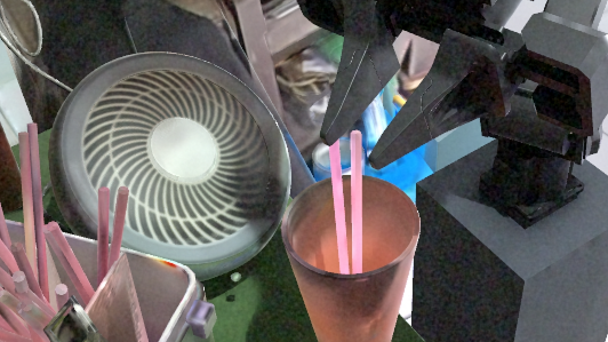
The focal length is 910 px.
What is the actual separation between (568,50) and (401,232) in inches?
8.58

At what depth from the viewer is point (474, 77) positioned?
0.46m

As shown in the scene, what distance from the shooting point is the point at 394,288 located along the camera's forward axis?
1.897 feet

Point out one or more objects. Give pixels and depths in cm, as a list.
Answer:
- thin looped cable (6, 21): 94.2 cm

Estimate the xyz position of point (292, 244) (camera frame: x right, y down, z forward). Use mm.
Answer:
(-8, 47, 590)

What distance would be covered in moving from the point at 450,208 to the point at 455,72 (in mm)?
373

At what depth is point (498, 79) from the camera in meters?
0.45

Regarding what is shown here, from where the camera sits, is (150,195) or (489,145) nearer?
(150,195)

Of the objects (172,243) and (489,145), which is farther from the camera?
(489,145)

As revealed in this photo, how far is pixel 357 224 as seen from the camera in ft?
1.88

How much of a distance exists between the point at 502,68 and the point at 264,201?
1.083 ft

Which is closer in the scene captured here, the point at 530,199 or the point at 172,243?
the point at 172,243

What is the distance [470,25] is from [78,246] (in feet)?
0.92

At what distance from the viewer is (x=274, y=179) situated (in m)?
0.75

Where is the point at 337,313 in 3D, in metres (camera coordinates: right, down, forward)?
(0.022, 0.092, 0.585)

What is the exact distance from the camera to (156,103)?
2.401ft

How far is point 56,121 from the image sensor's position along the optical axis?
706mm

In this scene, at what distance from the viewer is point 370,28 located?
47.1 cm
